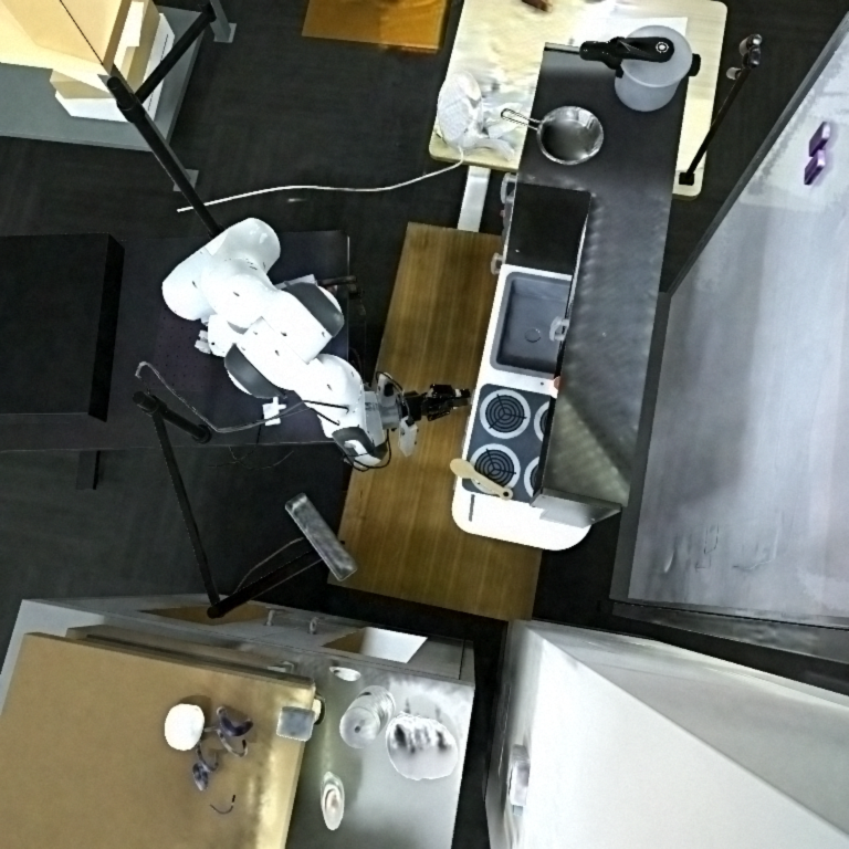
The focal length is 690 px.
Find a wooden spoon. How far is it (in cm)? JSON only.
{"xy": [464, 467], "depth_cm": 157.2}
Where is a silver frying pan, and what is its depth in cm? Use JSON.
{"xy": [574, 128], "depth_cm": 134.7}
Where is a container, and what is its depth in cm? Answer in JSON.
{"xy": [639, 92], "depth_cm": 129.6}
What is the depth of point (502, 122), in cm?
194.7
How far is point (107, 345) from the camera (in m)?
1.750
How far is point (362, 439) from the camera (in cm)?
135.5
